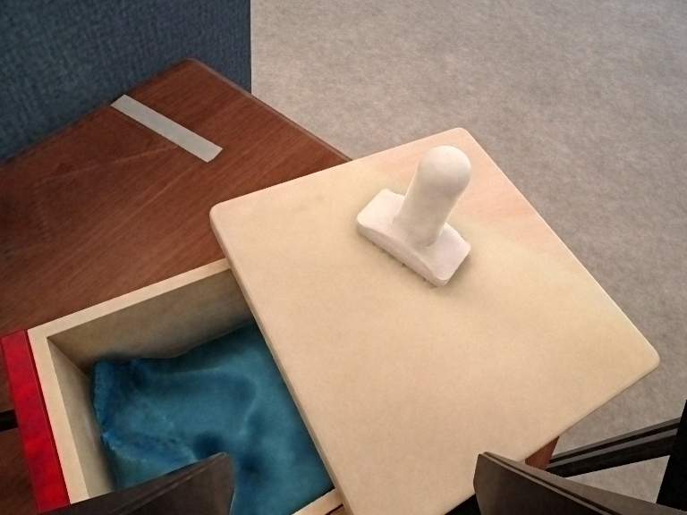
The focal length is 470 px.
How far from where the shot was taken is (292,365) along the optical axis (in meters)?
0.174

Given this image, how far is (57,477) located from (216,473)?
3.66 inches

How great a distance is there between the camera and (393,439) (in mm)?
166

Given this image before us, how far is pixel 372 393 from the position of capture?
17.3cm

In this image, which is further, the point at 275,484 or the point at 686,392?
the point at 686,392

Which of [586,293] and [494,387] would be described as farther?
[586,293]

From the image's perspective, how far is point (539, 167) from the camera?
1.371 m

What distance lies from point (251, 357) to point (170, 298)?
5.2 centimetres

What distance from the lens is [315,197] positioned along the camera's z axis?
217 millimetres

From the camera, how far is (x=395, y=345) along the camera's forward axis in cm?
18.5

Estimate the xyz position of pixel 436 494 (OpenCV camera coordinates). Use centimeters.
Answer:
(3.1, 8.0, 15.9)

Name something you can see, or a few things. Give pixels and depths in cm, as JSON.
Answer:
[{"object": "white utensil", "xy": [409, 234], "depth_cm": 19.4}]

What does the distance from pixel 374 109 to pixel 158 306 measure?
1.281 m

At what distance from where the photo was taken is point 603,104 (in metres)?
1.580

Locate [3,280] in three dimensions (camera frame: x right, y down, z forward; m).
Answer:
(-0.200, 0.013, 0.277)

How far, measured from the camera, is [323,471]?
20.1 cm

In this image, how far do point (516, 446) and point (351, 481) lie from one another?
62mm

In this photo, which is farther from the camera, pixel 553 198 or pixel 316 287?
pixel 553 198
